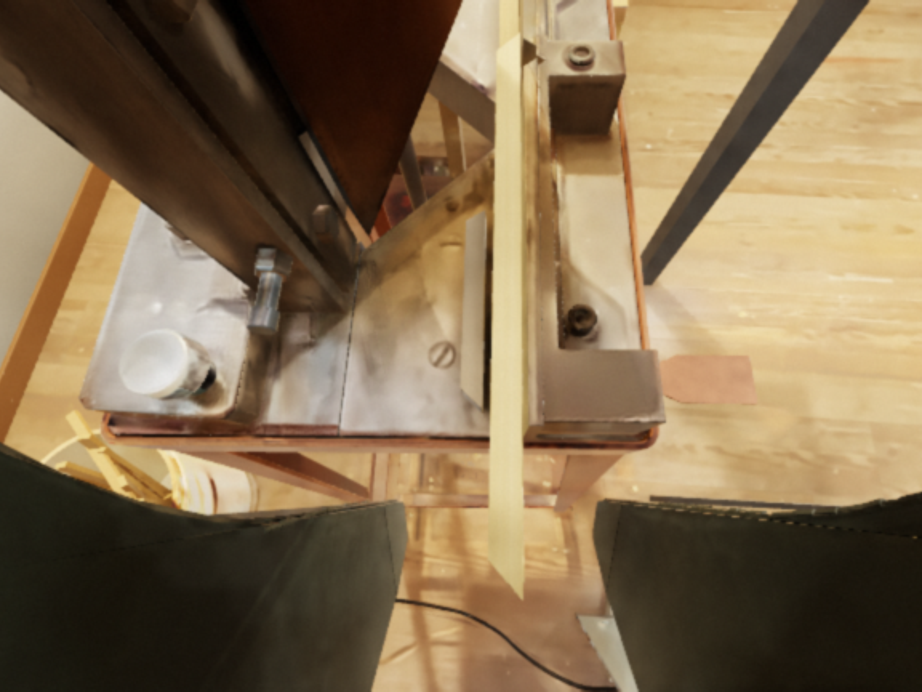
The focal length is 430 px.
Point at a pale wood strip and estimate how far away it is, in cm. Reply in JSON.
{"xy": [506, 162], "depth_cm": 17.1}
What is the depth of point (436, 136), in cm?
141.9
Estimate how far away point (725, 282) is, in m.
1.24
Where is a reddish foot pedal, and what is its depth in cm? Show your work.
Location: (679, 386)
Opposite edges: (707, 403), (708, 355)
Size in the image = sqrt((708 - 707)^2 + (403 - 355)^2) = 48 px
Real size: about 8.4 cm
Distance from the camera = focal length * real size / size in the image = 430 * 8.4 / 48 = 75.2 cm
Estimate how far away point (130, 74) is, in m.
0.08
